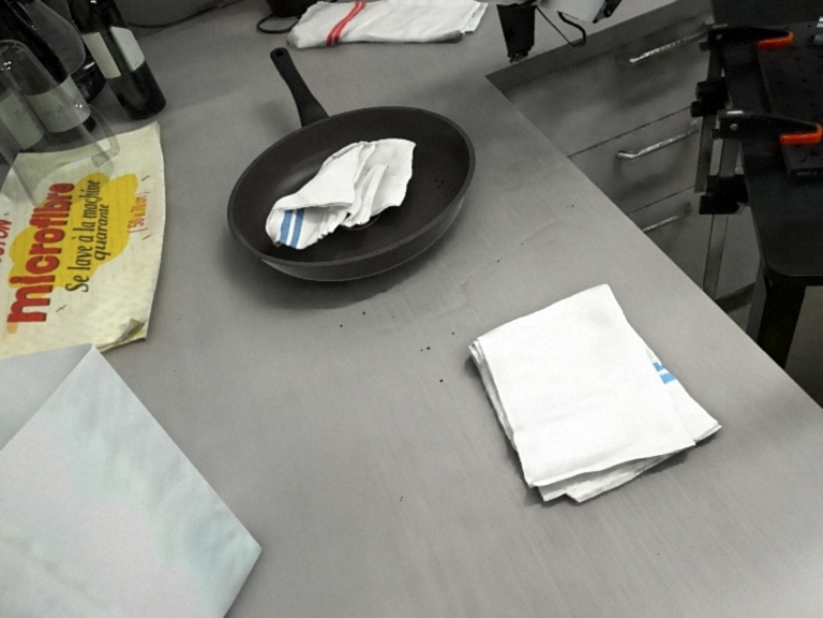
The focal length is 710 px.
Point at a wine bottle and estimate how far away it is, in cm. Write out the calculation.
Pixel: (143, 94)
Edges: (97, 65), (137, 43)
Size in the image = √((137 − 97)² + (65 − 43)²) = 46 px
Actual size ≈ 7.4 cm
Depth = focal length × actual size / size in the image = 710 × 7.4 / 46 = 114.2 cm
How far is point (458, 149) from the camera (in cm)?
90.4
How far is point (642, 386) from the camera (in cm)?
62.7
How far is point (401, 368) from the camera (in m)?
0.725
